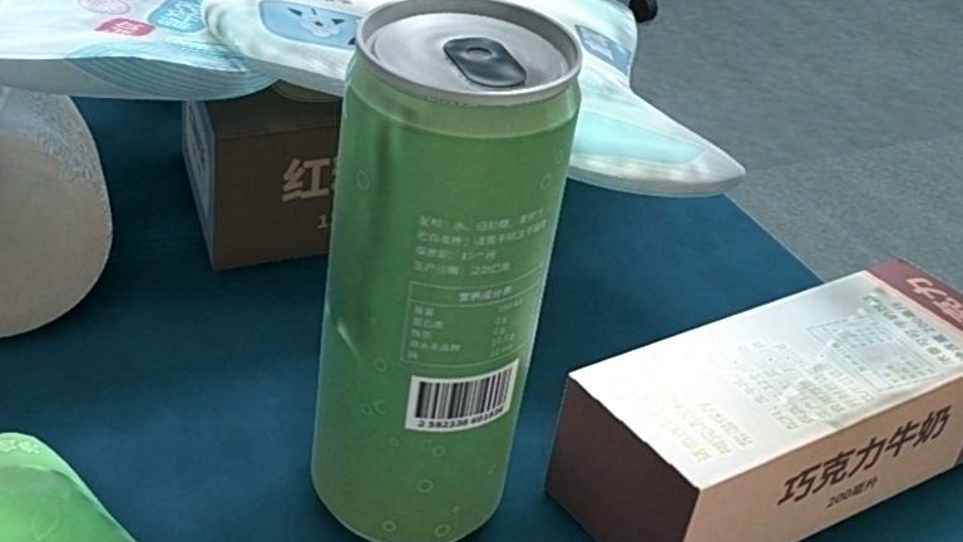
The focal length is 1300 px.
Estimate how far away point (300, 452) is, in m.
0.40
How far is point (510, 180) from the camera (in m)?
0.30
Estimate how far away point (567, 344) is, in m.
0.45
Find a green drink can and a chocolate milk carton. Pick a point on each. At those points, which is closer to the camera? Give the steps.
Green drink can: at (399, 395), depth ~ 33.2 cm
Chocolate milk carton: at (853, 363), depth ~ 38.0 cm
Comparison: 33.2 < 38.0
Closer: green drink can
